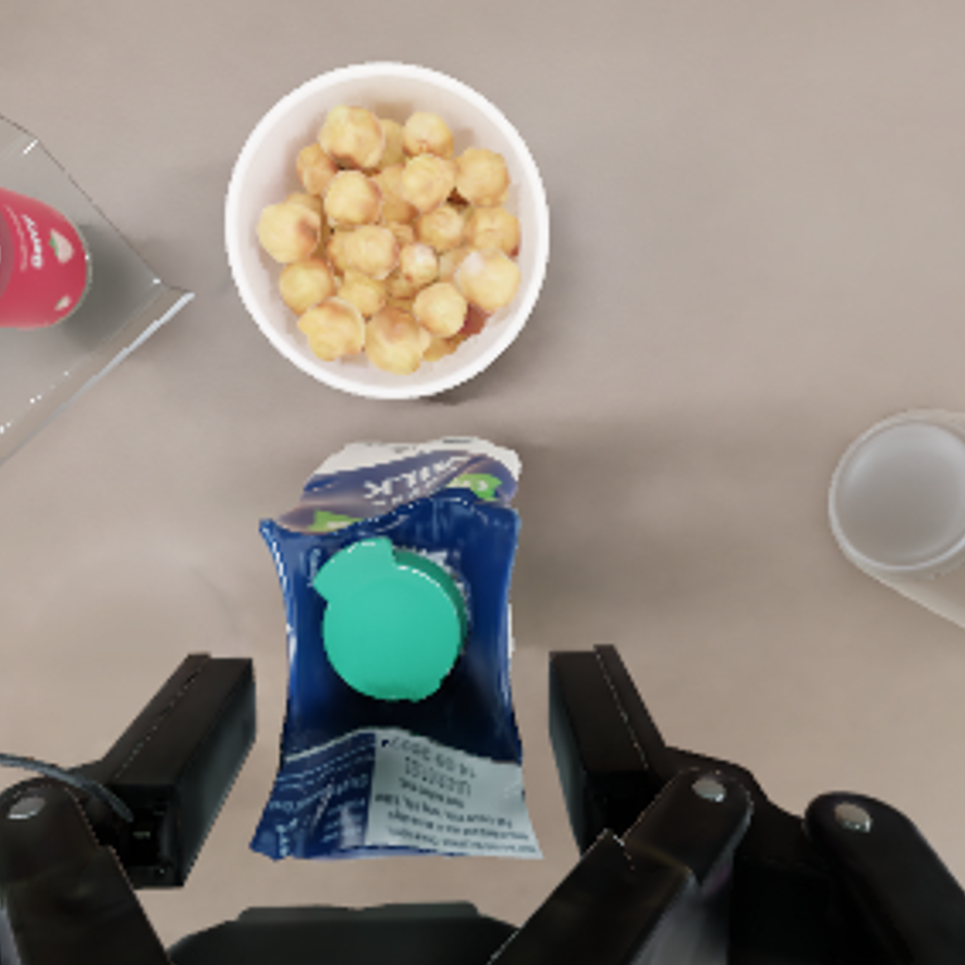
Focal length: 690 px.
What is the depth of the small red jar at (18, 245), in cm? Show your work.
True span ≈ 4.8 cm
Edge pixels: (13, 327), (22, 194)
Apparent span = sqrt((22 - 13)^2 + (327 - 194)^2) = 133 px
Distance from the camera = focal length * true span / apparent span = 690 * 4.8 / 133 = 24.9 cm
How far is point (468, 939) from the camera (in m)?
0.081
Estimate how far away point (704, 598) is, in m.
0.348
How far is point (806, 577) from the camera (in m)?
0.348
